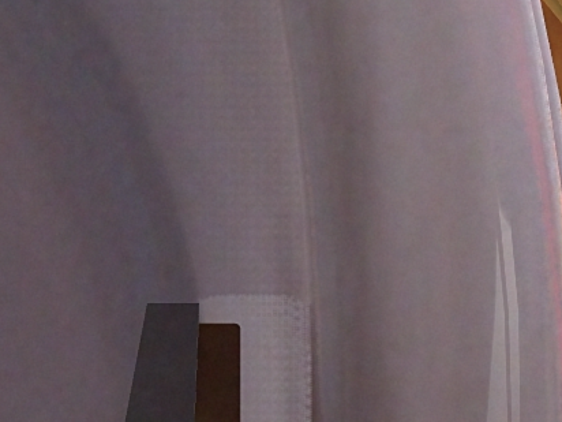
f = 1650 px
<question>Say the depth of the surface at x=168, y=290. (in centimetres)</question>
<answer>22.6 cm</answer>
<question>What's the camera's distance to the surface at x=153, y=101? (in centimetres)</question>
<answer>21.5 cm</answer>
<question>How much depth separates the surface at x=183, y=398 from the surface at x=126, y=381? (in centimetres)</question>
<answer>12.0 cm</answer>
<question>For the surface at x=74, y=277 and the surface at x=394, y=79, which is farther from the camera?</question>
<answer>the surface at x=74, y=277</answer>
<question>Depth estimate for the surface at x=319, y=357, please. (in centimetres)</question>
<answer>9.9 cm</answer>
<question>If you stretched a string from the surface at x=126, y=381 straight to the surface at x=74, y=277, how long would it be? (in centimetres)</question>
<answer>1.7 cm</answer>
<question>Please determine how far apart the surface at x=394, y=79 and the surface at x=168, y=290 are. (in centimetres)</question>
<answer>13.0 cm</answer>
